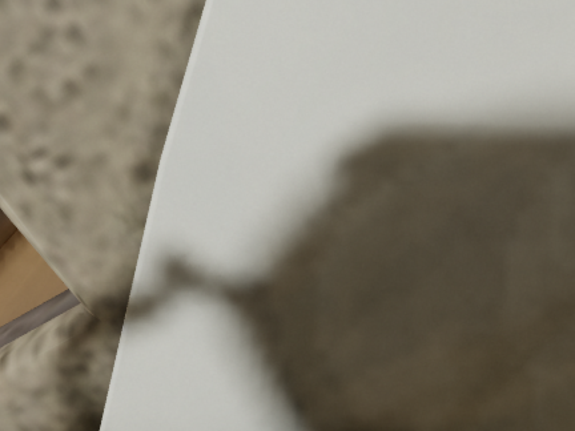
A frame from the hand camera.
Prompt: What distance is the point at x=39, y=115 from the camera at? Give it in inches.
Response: Roughly 5.0 in.

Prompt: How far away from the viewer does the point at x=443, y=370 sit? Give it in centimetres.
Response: Maybe 13.9 cm.

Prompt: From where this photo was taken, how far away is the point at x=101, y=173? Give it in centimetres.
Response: About 13.1 cm.

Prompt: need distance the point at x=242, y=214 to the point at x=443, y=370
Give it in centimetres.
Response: Just about 5.5 cm.

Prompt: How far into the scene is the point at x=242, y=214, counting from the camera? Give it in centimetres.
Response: Estimated at 12.5 cm.

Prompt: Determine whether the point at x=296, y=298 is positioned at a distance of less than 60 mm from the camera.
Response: No.

